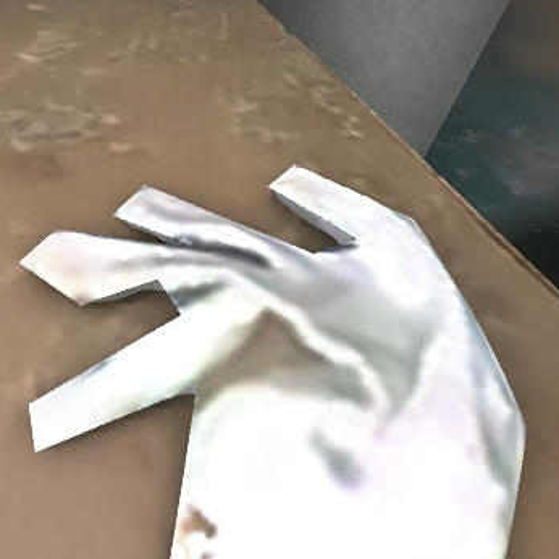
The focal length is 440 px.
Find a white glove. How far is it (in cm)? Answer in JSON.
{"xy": [390, 458], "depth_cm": 7.7}
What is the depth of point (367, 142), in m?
0.155
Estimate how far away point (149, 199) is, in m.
0.119
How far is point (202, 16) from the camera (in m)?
0.203
